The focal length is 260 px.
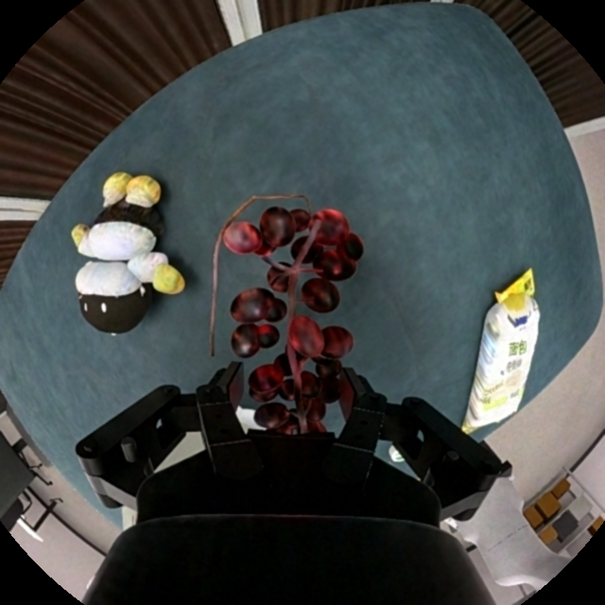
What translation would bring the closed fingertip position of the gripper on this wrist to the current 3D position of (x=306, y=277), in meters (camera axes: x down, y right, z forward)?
(-0.073, 0.011, 0.114)

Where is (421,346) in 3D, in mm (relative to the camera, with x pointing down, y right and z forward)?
(53, 142, 283)

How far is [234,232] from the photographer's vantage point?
0.379 feet

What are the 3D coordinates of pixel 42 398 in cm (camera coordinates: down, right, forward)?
(19.7, -53.6, 30.5)

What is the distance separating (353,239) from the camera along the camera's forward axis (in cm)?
12.5

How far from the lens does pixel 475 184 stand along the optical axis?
0.790 ft

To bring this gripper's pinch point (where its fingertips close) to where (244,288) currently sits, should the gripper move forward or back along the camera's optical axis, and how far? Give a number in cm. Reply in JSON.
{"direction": "forward", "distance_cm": 11.6}

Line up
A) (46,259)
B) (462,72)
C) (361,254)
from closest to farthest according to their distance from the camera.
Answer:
(361,254) → (462,72) → (46,259)

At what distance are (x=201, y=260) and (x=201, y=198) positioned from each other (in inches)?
2.62

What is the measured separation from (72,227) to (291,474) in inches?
15.44

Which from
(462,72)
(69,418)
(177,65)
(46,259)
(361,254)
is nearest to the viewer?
(361,254)

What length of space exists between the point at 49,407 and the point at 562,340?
100.2cm

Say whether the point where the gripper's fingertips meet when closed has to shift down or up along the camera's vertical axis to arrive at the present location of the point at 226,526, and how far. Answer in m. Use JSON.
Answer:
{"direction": "up", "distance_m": 0.020}

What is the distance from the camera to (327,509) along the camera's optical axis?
4.8 cm

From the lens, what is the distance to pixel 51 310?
0.266 m

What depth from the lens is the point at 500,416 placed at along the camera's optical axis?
0.273 m

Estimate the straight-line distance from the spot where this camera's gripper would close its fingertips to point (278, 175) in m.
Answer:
0.200

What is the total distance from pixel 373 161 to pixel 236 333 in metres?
0.225

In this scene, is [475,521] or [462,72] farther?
[475,521]

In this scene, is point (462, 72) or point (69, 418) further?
point (69, 418)

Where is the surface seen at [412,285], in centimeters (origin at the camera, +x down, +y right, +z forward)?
(-1.8, 12.2, 26.7)

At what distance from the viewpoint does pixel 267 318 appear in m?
0.137

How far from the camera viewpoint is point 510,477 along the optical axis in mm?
336

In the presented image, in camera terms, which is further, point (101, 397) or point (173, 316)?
point (101, 397)

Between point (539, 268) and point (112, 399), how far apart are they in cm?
67.2

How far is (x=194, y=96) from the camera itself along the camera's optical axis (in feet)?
0.703

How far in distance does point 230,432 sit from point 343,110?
0.301 m
